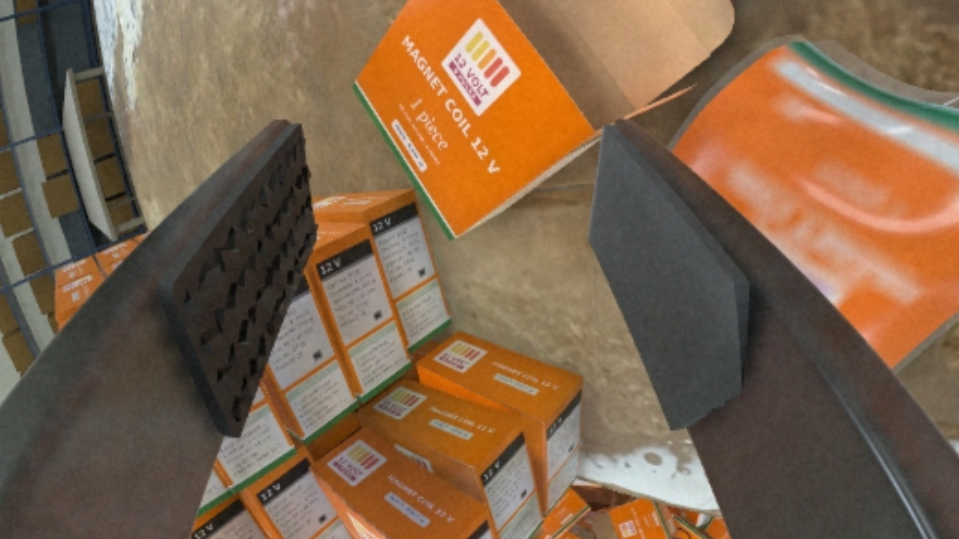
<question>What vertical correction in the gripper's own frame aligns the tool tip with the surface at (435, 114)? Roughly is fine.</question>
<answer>down by 0.03 m</answer>
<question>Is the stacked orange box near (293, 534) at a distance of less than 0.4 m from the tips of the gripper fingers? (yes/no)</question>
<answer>yes</answer>
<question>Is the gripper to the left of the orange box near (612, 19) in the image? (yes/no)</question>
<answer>yes</answer>
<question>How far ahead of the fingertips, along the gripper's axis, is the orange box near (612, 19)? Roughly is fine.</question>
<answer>approximately 0.13 m</answer>
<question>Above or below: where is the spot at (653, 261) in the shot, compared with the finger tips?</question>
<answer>below</answer>
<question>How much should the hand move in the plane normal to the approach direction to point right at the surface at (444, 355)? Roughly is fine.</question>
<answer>left by 0.01 m and down by 0.21 m</answer>
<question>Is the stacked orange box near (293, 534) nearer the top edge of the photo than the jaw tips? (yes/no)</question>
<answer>no</answer>
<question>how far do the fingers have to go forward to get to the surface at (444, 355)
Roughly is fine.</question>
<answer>approximately 0.16 m</answer>
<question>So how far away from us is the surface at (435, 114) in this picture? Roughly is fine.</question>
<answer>approximately 0.23 m</answer>
